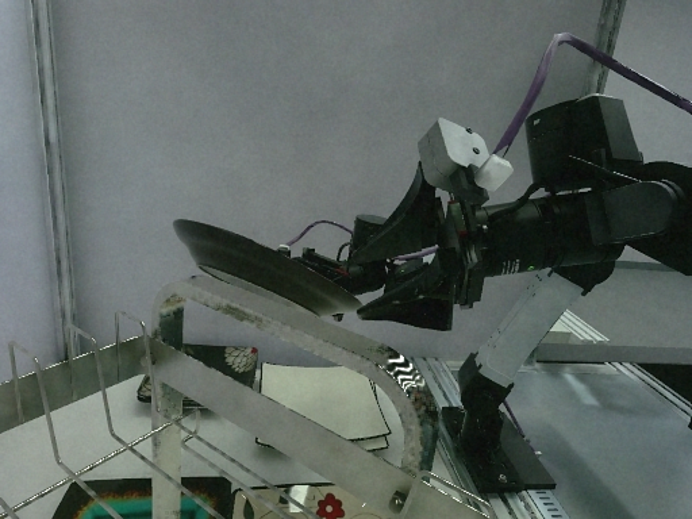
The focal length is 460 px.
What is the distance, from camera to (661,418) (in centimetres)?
93.8

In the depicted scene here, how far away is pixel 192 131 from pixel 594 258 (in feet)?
2.45

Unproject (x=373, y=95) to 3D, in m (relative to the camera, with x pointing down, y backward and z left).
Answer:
(-0.319, -0.888, -0.054)

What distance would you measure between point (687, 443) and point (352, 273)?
2.434 feet

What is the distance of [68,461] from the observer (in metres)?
0.67

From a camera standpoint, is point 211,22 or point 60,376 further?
point 211,22

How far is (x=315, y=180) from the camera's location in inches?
36.40

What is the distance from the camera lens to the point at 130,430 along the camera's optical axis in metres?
0.75

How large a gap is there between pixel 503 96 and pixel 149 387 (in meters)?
0.88

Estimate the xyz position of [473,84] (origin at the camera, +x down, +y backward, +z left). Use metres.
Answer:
(-0.347, -0.907, -0.253)

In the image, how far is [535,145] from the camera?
0.36 metres

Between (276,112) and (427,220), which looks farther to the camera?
(276,112)

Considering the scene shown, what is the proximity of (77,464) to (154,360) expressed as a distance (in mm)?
503

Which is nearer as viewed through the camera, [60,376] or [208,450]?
[60,376]

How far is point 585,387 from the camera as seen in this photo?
102.7 cm

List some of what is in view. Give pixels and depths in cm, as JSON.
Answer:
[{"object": "silver metal dish rack", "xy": [281, 430], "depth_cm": 25.5}]

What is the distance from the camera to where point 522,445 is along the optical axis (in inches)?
31.27

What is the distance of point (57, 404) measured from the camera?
0.27m
